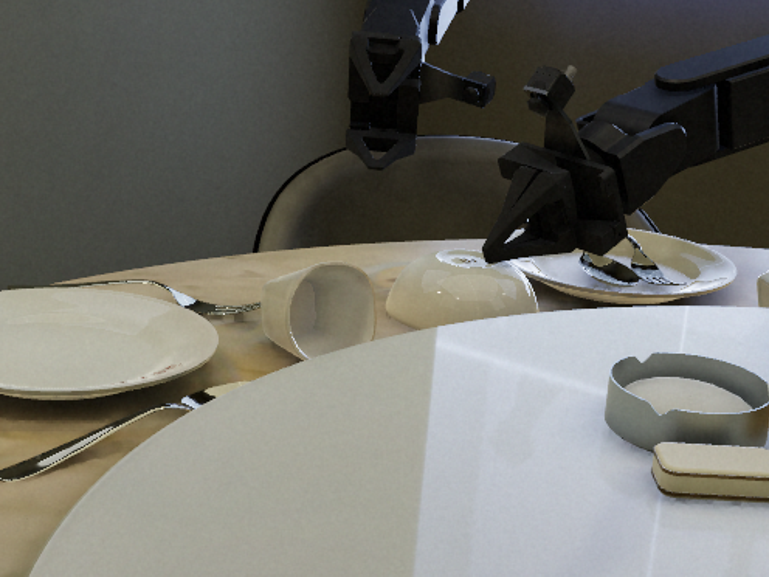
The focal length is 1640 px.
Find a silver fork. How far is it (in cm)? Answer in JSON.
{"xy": [191, 306], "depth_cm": 120.7}
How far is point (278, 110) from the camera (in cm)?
303.4
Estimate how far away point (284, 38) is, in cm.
300.2
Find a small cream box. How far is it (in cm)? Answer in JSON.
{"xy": [681, 459], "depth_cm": 90.4}
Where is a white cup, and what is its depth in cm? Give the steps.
Position in the image: (310, 301)
Edge pixels: (262, 326), (375, 293)
Span in the image = sqrt((375 - 262)^2 + (326 - 293)^2) = 118 px
Real span ≈ 8.4 cm
Depth = focal length * real span / span in the image = 1640 * 8.4 / 118 = 116.7 cm
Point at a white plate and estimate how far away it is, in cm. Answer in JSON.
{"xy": [137, 328], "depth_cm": 112.9}
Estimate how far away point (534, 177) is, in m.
1.254
